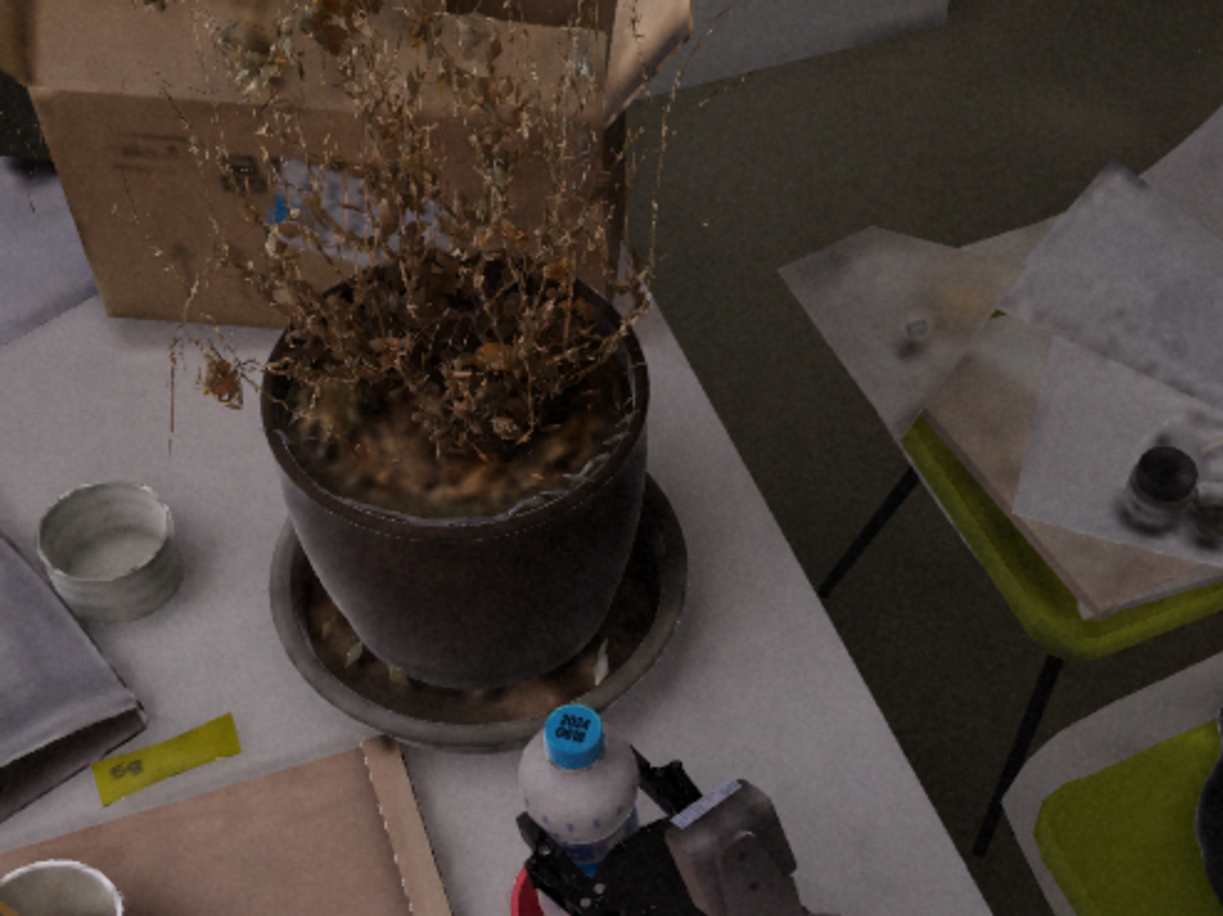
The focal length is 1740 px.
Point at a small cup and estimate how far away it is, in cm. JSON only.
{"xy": [95, 529], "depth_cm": 117.5}
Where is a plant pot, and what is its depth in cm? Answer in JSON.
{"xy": [534, 395], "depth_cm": 99.1}
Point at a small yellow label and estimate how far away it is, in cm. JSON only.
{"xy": [122, 778], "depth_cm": 107.6}
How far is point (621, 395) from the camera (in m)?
1.033
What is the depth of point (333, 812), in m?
1.074
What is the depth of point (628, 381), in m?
1.067
